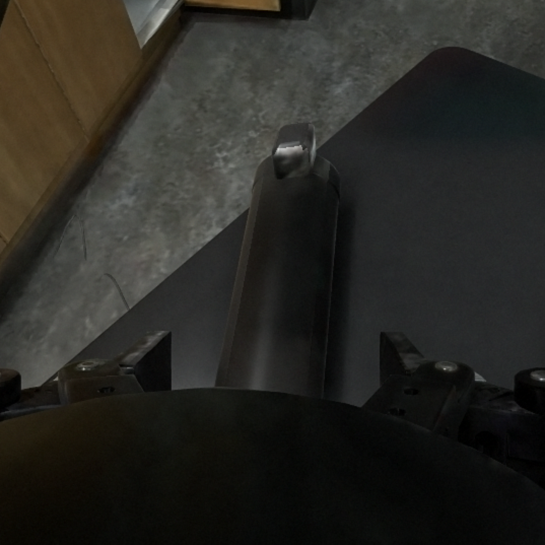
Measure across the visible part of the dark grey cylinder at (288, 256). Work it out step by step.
Actual span: about 3.8 cm
Edge pixels: (240, 251), (333, 262)
Span in pixels = sqrt((333 - 240)^2 + (262 - 251)^2) = 94 px
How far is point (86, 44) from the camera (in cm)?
123.6
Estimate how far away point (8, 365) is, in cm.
109.4
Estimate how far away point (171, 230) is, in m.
1.272
